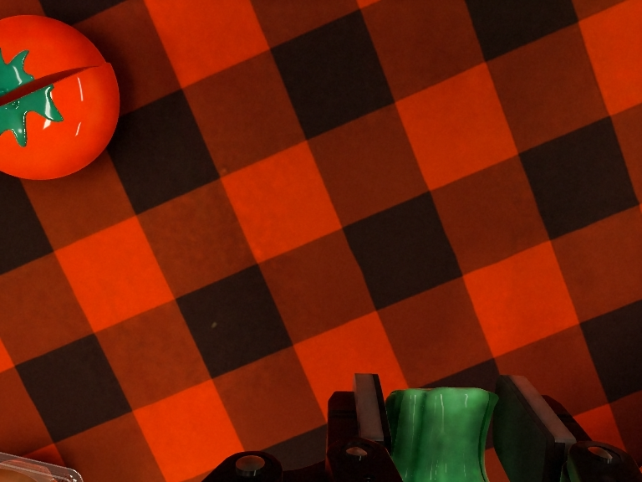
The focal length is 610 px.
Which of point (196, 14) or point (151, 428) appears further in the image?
point (151, 428)

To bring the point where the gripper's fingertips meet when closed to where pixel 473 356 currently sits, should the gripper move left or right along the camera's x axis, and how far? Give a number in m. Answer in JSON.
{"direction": "right", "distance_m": 0.037}

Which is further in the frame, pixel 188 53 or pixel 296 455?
pixel 296 455

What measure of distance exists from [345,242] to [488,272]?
63mm

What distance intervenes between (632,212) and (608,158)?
25mm

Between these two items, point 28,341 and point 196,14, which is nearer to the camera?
point 196,14

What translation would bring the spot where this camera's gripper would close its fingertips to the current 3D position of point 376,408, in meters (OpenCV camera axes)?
(-0.017, -0.007, -0.026)

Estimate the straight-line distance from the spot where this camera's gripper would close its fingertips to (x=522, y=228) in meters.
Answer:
0.121

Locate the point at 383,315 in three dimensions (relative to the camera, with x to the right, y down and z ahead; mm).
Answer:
(27, 32, 266)

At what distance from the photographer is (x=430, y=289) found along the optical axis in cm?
26.4

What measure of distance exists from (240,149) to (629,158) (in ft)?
0.535

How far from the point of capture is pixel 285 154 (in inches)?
10.07

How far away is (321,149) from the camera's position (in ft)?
0.837

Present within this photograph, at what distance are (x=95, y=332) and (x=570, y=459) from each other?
8.37 inches

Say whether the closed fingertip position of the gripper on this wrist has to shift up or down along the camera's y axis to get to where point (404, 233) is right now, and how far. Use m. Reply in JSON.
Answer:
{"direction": "up", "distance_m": 0.049}

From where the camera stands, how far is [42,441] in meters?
0.278

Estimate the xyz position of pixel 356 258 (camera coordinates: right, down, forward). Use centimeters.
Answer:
(1.5, 0.7, 26.2)

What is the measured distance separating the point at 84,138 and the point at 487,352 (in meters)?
0.188

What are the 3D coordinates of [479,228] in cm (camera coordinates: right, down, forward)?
(6.8, -0.6, 25.9)

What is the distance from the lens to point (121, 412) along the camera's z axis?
275 millimetres

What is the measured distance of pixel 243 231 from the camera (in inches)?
10.28

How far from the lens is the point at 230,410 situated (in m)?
0.274

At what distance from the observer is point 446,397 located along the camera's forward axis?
0.480 feet

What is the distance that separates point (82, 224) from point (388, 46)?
150 mm

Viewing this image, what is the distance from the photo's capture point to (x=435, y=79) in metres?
0.250
